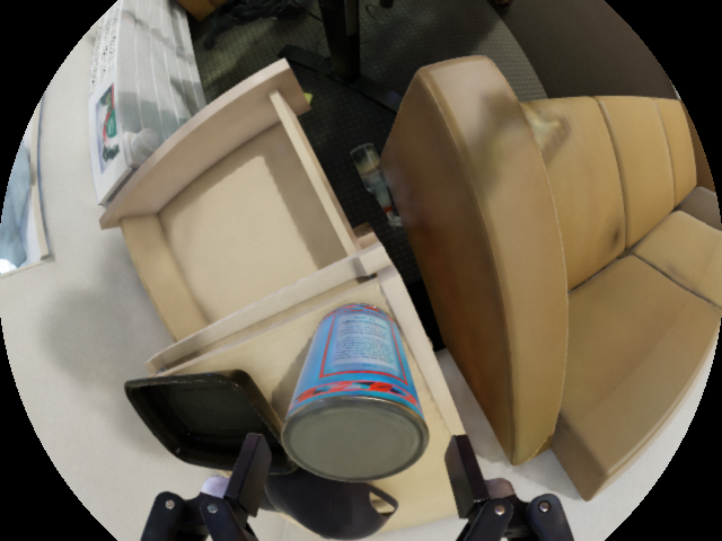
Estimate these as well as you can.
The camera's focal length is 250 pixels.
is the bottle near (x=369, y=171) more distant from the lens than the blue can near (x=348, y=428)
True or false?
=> true
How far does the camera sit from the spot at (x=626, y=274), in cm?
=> 42.1
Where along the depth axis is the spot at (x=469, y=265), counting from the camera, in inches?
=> 12.1
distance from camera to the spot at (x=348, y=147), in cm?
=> 84.3
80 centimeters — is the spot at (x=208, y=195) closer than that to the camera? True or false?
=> true
